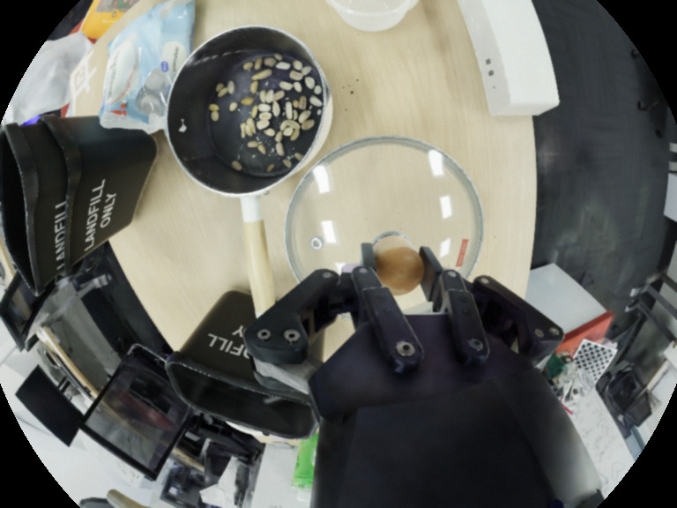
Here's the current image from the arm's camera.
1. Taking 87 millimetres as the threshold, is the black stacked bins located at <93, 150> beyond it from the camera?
Yes.
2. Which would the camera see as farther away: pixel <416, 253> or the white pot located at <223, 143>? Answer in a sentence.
Of the pair pixel <416, 253> and the white pot located at <223, 143>, the one farther out is the white pot located at <223, 143>.
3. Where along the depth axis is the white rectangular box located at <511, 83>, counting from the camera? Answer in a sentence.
The distance from the camera to the white rectangular box located at <511, 83> is 165 millimetres.
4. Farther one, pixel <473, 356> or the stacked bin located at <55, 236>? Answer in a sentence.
Of the pair pixel <473, 356> and the stacked bin located at <55, 236>, the one farther out is the stacked bin located at <55, 236>.
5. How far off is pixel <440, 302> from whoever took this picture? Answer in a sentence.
Pixel <440, 302> lies at roughly 126 millimetres from the camera.
